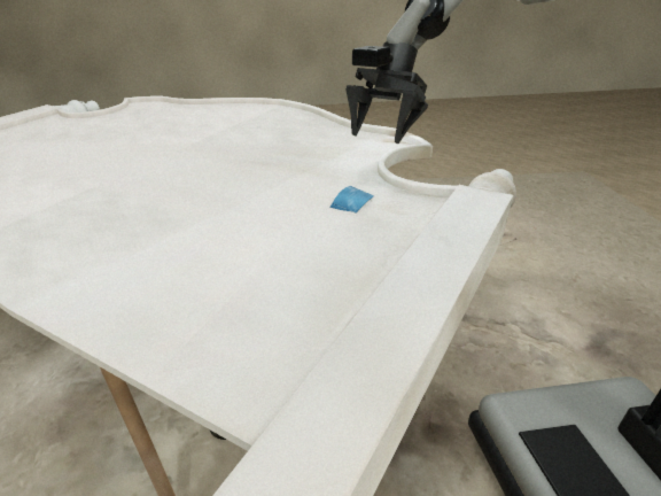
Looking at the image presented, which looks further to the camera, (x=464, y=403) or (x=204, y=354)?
(x=464, y=403)

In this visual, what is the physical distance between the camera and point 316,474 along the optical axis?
33.8cm

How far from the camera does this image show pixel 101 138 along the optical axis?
3.646 ft

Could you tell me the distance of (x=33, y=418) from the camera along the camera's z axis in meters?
1.305

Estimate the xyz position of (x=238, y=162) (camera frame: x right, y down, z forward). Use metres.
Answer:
(-0.212, -0.195, 0.939)

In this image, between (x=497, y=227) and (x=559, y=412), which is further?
(x=559, y=412)

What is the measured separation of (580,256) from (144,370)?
217.5 centimetres

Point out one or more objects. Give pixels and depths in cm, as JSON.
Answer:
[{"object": "blue folded sheet", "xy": [354, 199], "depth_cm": 75.5}]

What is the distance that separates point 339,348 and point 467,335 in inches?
52.52

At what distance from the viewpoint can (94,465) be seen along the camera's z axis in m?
1.183

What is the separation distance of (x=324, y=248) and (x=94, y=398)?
47.43 inches

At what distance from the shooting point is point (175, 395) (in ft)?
1.374

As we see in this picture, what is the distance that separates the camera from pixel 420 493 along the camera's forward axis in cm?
115.8

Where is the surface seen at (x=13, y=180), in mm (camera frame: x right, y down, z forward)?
(-716, -152, 883)

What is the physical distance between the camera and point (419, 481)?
118.4 cm

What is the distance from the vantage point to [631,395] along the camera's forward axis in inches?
47.33

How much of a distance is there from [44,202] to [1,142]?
0.520 meters

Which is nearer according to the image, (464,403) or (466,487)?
(466,487)
